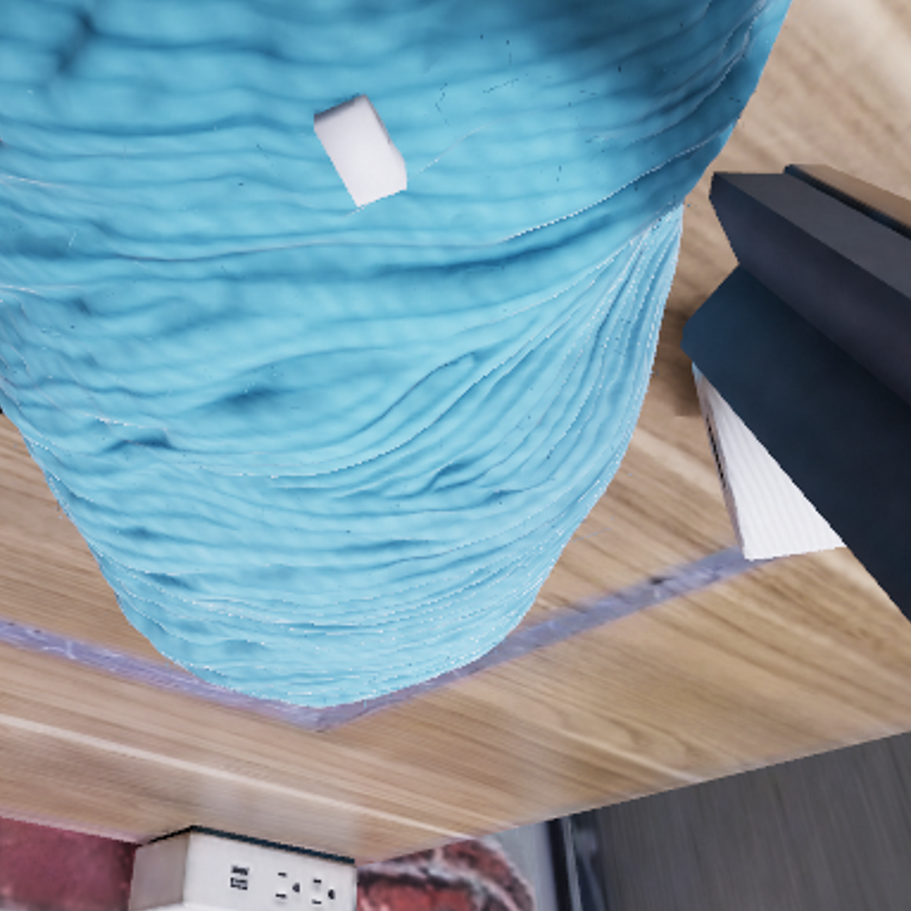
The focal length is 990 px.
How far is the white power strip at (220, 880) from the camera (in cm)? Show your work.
Real span ≈ 15.4 cm
Endpoints: (133, 867), (356, 901)
Span in pixels = √((356 − 133)² + (901 − 867)²) = 226 px
Distance = focal length × real span ÷ span in pixels = 990 × 15.4 ÷ 226 = 67.5 cm
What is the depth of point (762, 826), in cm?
162.4
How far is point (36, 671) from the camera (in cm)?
43.4
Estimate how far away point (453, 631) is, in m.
0.166
